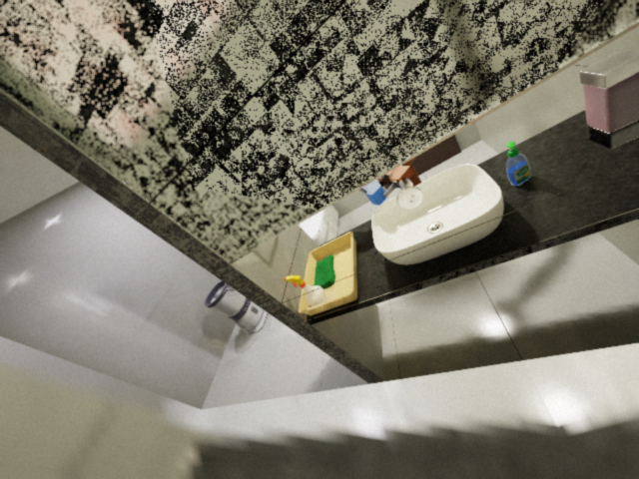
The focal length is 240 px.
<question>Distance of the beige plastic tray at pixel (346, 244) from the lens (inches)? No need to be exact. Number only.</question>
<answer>51</answer>
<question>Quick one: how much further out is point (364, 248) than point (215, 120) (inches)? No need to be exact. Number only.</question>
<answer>24</answer>
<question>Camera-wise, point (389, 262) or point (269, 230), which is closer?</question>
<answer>point (269, 230)</answer>
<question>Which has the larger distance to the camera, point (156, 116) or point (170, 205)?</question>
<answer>point (170, 205)</answer>
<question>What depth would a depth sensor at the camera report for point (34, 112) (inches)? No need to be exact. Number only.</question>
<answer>23</answer>
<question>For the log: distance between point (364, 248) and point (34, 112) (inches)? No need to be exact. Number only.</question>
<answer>46</answer>
